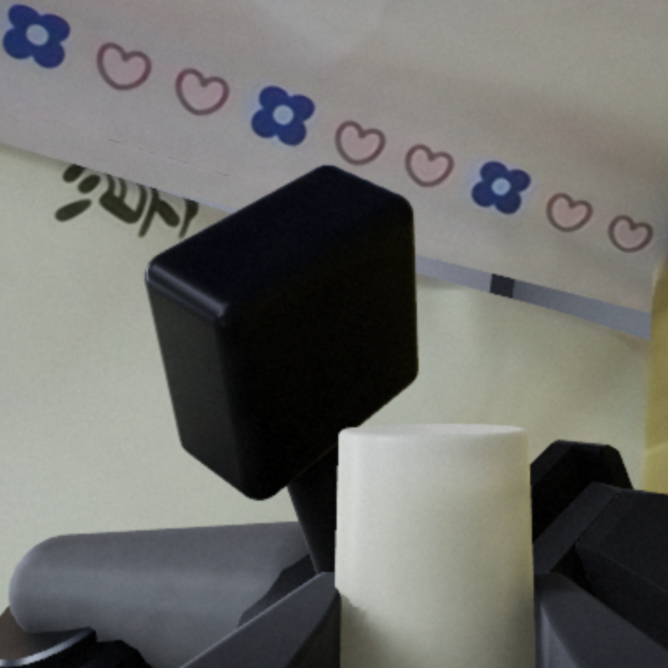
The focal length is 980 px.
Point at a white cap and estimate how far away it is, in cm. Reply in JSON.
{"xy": [450, 489], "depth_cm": 7.4}
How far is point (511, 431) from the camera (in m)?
0.078
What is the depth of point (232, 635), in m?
0.064
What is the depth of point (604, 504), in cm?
18.1
